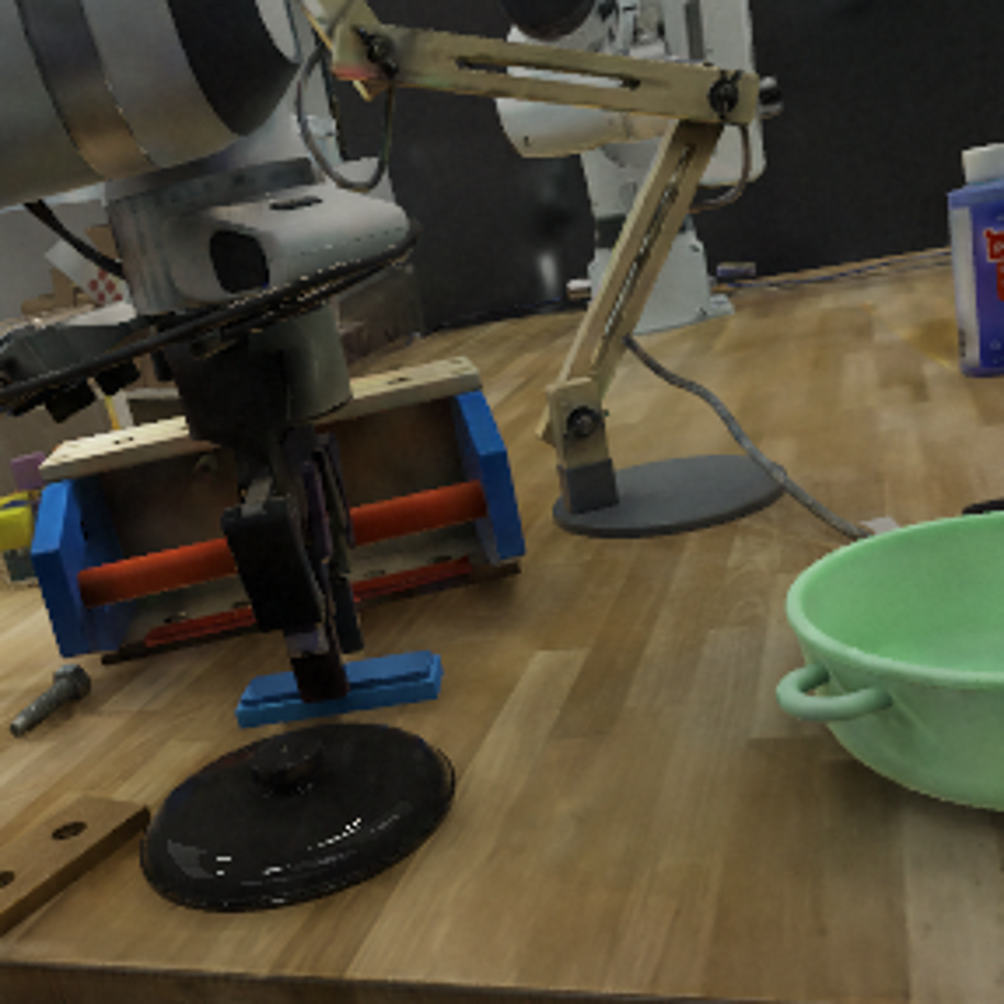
Input: Which is closest to the camera between the light green bowl located at <890, 645> and the lamp located at <648, 89>?
Output: The light green bowl.
Input: How long is the black pot lid located at <229, 820>, as best you can tell?
Output: Around 12.2 cm.
Input: distance from camera to the blue bottle located at <991, 211>?
Output: Around 86.5 cm.
